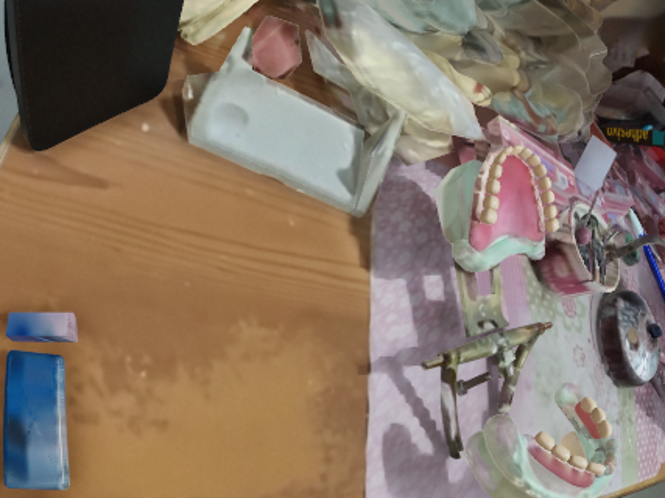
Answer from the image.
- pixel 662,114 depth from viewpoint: 0.43 m
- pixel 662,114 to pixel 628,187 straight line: 0.11 m
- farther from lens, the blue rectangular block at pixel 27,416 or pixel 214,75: pixel 214,75
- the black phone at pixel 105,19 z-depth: 0.15 m
